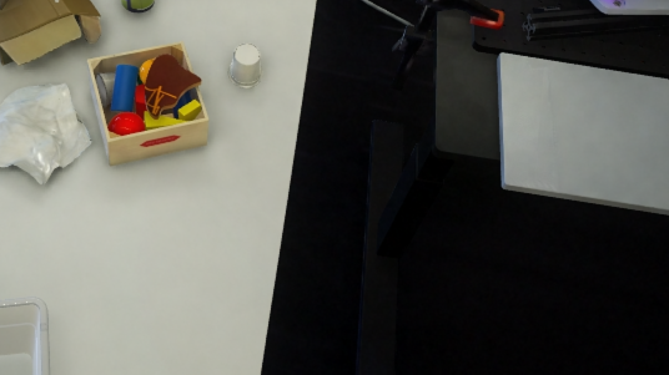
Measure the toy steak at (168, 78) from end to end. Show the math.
Actual span ≈ 6.8 cm
Edges: (144, 99), (182, 67)
Apparent span = √((182 - 144)² + (99 - 67)²) = 50 px
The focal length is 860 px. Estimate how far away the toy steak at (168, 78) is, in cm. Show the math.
Depth = focal length × actual span / apparent span = 860 × 6.8 / 50 = 117.0 cm
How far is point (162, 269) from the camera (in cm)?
104.9
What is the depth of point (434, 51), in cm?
109.8
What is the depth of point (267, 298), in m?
1.040
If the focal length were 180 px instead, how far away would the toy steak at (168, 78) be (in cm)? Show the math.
Depth = focal length × actual span / apparent span = 180 × 6.8 / 50 = 24.5 cm
